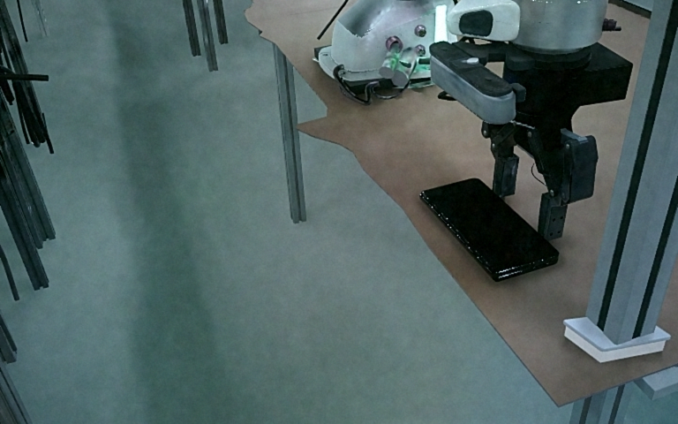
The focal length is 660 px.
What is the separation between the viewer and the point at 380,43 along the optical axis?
971 millimetres

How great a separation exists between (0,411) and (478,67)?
3.332 ft

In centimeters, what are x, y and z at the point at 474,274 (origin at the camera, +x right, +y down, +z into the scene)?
(13.0, 6.0, 63.6)

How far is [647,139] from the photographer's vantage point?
17.41 inches

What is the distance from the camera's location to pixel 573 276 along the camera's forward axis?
0.63m

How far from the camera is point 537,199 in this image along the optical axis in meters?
0.74

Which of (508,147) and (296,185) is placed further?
(296,185)

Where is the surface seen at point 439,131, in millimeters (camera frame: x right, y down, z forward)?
(132, -107, 877)

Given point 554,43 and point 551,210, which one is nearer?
point 554,43

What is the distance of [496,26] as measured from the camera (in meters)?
0.57

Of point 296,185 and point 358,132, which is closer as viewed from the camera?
point 358,132

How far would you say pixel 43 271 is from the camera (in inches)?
70.64

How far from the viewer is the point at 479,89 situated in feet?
1.79

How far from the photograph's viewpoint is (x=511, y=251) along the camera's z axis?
2.107 ft

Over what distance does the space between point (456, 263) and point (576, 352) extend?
14.5 centimetres

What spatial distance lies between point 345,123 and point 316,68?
20.3 centimetres

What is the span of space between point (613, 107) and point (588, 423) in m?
0.43
